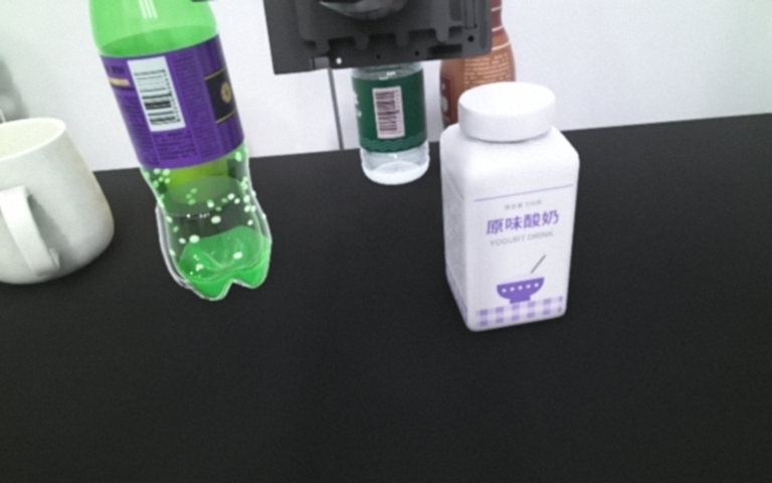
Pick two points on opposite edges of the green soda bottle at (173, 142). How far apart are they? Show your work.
Actual span ≈ 6.0 cm
Edges: (135, 155), (241, 120)
Apparent span = √((241 − 135)² + (155 − 120)²) = 112 px
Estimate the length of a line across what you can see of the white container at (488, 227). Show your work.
Actual span ≈ 7.2 cm
Edges: (444, 227), (572, 227)
Apparent span = 572 − 444 = 128 px
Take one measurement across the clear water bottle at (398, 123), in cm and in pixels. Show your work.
Actual span ≈ 5.7 cm
Edges: (356, 127), (427, 121)
Apparent span = √((427 − 356)² + (127 − 121)²) = 71 px
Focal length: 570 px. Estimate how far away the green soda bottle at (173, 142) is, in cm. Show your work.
Distance = focal length × actual span ÷ apparent span = 570 × 6.0 ÷ 112 = 30.5 cm
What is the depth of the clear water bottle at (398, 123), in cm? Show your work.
Distance = focal length × actual span ÷ apparent span = 570 × 5.7 ÷ 71 = 45.8 cm
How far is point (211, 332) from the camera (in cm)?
33.8
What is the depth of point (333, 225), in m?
0.429
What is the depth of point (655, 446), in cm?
24.5
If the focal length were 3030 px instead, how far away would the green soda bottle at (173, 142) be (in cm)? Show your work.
Distance = focal length × actual span ÷ apparent span = 3030 × 6.0 ÷ 112 = 162.3 cm
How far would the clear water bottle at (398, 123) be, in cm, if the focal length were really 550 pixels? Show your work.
Distance = focal length × actual span ÷ apparent span = 550 × 5.7 ÷ 71 = 44.2 cm
